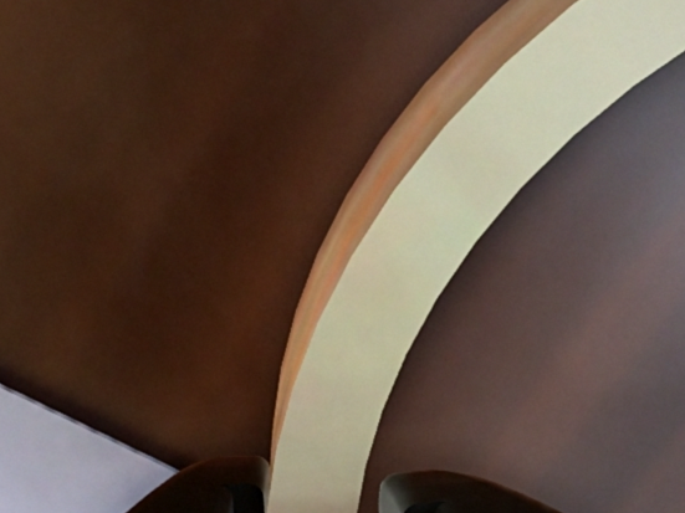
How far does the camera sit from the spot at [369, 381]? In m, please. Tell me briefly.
Estimated at 0.061 meters.
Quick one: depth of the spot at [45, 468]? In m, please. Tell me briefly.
0.082 meters.
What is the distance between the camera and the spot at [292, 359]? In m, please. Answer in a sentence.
That's 0.065 meters.
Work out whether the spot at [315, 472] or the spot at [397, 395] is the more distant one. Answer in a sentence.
The spot at [397, 395] sits farther back.
